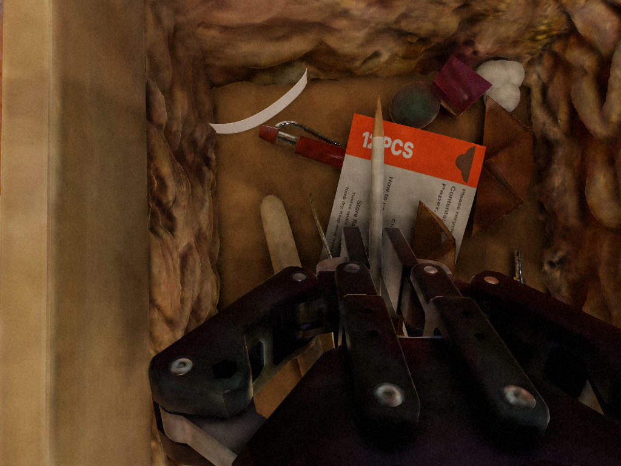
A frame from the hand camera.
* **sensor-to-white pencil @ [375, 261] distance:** 17 cm.
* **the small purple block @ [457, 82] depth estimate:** 17 cm.
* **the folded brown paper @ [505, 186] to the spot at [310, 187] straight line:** 9 cm.
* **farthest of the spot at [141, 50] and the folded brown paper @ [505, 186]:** The folded brown paper @ [505, 186].
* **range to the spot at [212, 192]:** 18 cm.
